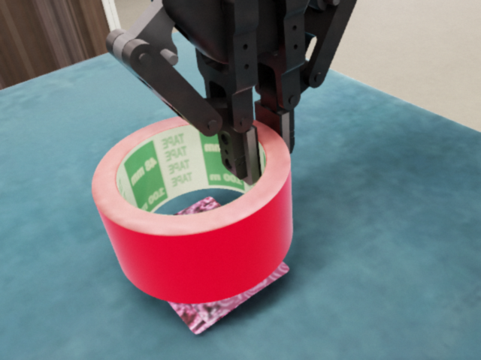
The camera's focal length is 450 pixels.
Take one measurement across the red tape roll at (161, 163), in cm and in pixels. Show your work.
True span ~ 9.1 cm
Edges: (99, 212), (292, 206)
Span in the image = sqrt((292 - 99)**2 + (212 - 206)**2) = 193 px
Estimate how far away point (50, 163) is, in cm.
36.9
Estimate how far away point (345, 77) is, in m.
0.439
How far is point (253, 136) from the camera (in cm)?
22.9
